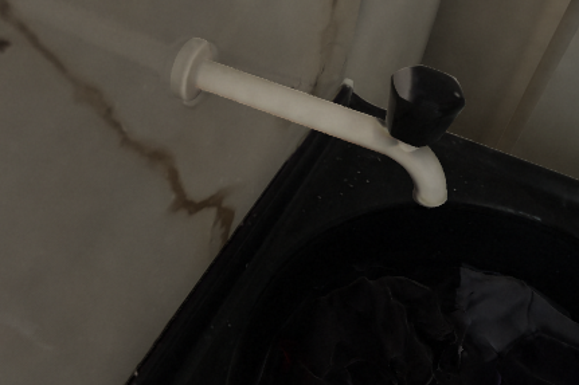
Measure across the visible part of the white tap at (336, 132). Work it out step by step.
Actual size: about 15.3 cm
Endpoints: (174, 62), (445, 180)
Apparent size = sqrt((445 - 174)^2 + (180 - 62)^2) = 296 px
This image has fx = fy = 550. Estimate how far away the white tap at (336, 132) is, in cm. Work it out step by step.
Distance from the camera = focal length * actual size / apparent size = 550 * 15.3 / 296 = 28.4 cm
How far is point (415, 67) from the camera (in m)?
0.27
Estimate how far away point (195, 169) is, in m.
0.37
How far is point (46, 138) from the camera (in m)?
0.22
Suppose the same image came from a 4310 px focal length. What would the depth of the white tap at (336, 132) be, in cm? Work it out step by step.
Distance from the camera = focal length * actual size / apparent size = 4310 * 15.3 / 296 = 222.8 cm
